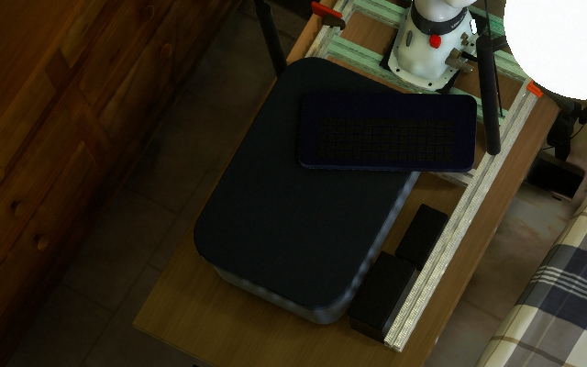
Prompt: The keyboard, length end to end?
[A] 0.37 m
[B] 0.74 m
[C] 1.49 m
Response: A

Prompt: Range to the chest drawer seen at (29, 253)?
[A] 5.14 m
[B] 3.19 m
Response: A

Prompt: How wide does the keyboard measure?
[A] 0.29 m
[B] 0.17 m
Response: B

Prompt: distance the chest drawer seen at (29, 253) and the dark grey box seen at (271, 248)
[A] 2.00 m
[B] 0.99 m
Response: B

